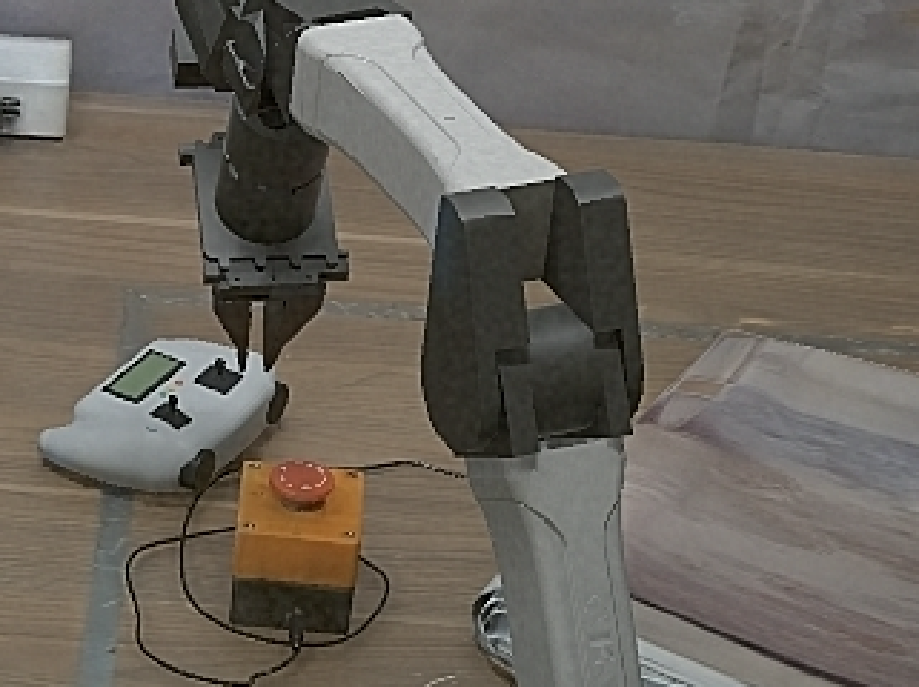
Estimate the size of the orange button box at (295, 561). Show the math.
True size: about 9.8 cm
Edge pixels: (289, 631), (305, 461)
Size in the image = sqrt((305 - 289)^2 + (631 - 461)^2) = 171 px
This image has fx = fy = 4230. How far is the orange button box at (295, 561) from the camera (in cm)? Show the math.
Distance from the camera = focal length * true size / size in the image = 4230 * 9.8 / 171 = 242.4 cm
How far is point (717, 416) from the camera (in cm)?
260.4
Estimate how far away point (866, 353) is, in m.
2.76
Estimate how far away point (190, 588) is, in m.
2.45
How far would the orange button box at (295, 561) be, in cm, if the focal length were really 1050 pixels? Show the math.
Distance from the camera = focal length * true size / size in the image = 1050 * 9.8 / 171 = 60.2 cm
